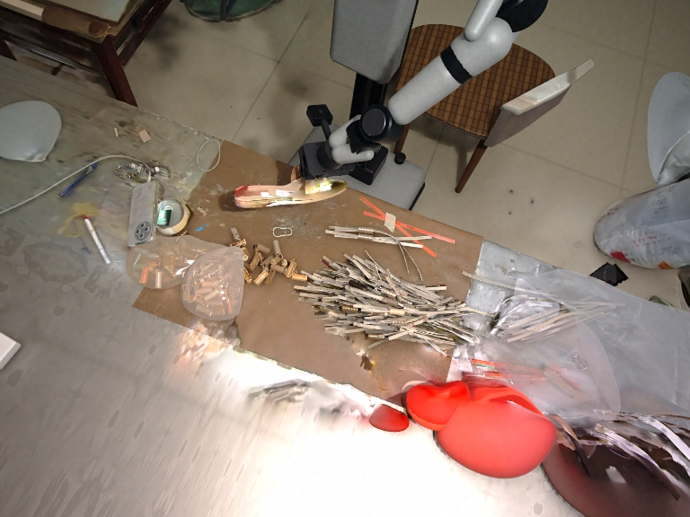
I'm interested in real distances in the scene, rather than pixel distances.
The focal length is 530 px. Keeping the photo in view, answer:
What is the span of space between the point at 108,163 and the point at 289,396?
27.95 inches

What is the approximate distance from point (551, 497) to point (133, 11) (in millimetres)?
1877

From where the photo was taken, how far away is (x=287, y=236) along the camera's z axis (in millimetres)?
1252

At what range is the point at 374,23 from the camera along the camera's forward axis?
3.873ft

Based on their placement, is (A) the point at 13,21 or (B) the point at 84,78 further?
(B) the point at 84,78

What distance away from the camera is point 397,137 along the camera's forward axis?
3.107 feet

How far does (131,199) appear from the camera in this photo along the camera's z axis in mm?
1240

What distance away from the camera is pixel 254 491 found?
1.03m

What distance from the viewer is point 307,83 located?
2354 mm

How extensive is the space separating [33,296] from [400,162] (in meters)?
1.28

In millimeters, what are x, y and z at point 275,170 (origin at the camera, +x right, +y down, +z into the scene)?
(-173, -219, 1322)

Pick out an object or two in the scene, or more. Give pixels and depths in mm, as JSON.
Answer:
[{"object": "beige sandal", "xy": [332, 188], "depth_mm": 1155}, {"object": "red plastic bag", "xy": [470, 416], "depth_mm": 1039}]

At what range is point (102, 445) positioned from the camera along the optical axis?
1033 millimetres

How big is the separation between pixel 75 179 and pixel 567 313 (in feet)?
3.88

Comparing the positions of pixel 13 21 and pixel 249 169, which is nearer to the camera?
pixel 249 169

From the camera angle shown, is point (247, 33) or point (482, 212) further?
point (247, 33)

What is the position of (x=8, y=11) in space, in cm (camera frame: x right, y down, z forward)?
(-117.9, -86.8, 187.0)

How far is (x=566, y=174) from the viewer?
7.501ft
